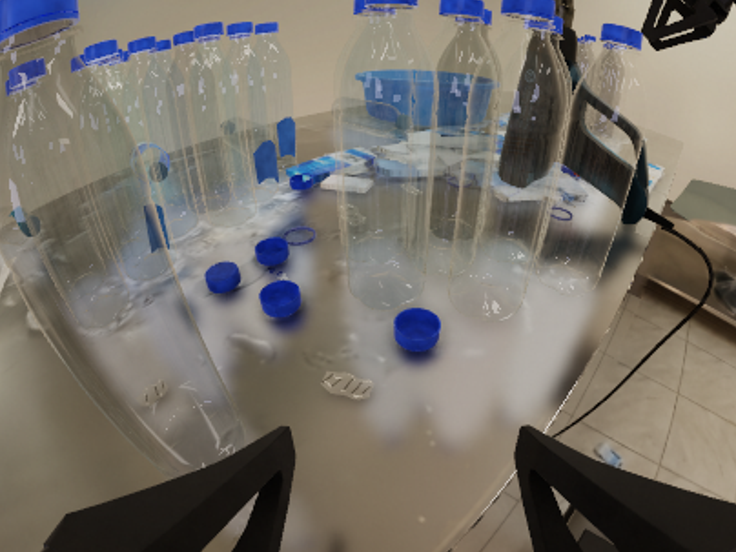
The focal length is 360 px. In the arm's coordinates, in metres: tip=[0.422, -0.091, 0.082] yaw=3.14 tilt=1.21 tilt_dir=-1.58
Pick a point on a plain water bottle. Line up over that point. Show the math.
Plain water bottle: at (224, 90)
Spot straight below the gripper: (401, 505)
Error right in the picture ≈ -0.159 m
Error up in the picture ≈ 0.258 m
Picture right, in the arm's axes = (cos(yaw), sin(yaw)) = (cos(3.14), sin(3.14)) = (-1.000, 0.002)
Picture up, in the arm's axes = (-sin(yaw), cos(yaw)) = (-0.002, -1.000)
Move = error right * picture right + error up * picture up = -0.159 * (-1.000, 0.002) + 0.258 * (-0.002, -1.000) = (0.158, -0.258) m
Target = tip + move = (0.422, -0.091) + (0.158, -0.258) = (0.580, -0.349) m
Length of the move = sqrt(0.158^2 + (-0.258)^2) = 0.303 m
Lined up before moving (within 0.02 m)? 0.303 >= 0.02, so no
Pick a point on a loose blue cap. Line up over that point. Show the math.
Loose blue cap: at (425, 327)
Spot straight below the gripper: (401, 505)
Error right in the picture ≈ 0.016 m
Error up in the picture ≈ 0.118 m
Picture right, in the arm's axes = (cos(yaw), sin(yaw)) = (cos(3.14), sin(3.14)) = (-1.000, 0.002)
Picture up, in the arm's axes = (-sin(yaw), cos(yaw)) = (-0.002, -1.000)
Move = error right * picture right + error up * picture up = 0.016 * (-1.000, 0.002) + 0.118 * (-0.002, -1.000) = (-0.016, -0.118) m
Target = tip + move = (0.422, -0.091) + (-0.016, -0.118) = (0.406, -0.209) m
Length of the move = sqrt((-0.016)^2 + (-0.118)^2) = 0.119 m
Lined up before moving (within 0.02 m)? 0.119 >= 0.02, so no
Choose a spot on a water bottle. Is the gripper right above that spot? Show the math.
Water bottle: at (518, 201)
Spot straight below the gripper: (401, 505)
Error right in the picture ≈ 0.061 m
Error up in the picture ≈ 0.121 m
Picture right, in the arm's axes = (cos(yaw), sin(yaw)) = (cos(3.14), sin(3.14)) = (-1.000, 0.002)
Picture up, in the arm's axes = (-sin(yaw), cos(yaw)) = (-0.002, -1.000)
Move = error right * picture right + error up * picture up = 0.061 * (-1.000, 0.002) + 0.121 * (-0.002, -1.000) = (-0.061, -0.121) m
Target = tip + move = (0.422, -0.091) + (-0.061, -0.121) = (0.361, -0.212) m
Length of the move = sqrt((-0.061)^2 + (-0.121)^2) = 0.136 m
Lined up (within 0.02 m)? 0.136 >= 0.02, so no
